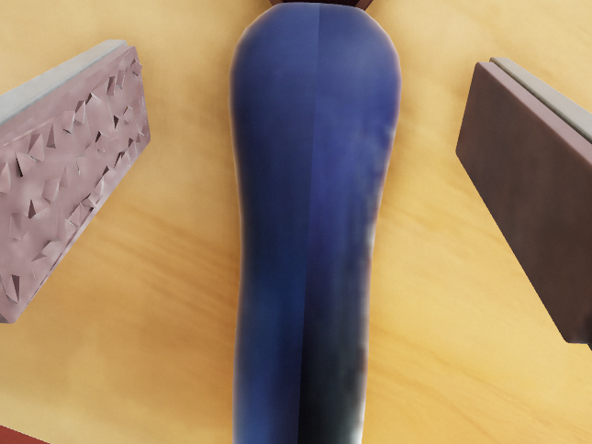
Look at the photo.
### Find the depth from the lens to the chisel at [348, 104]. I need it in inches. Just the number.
3.0

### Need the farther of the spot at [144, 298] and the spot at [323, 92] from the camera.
spot at [144, 298]

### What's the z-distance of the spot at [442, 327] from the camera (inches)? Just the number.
5.1

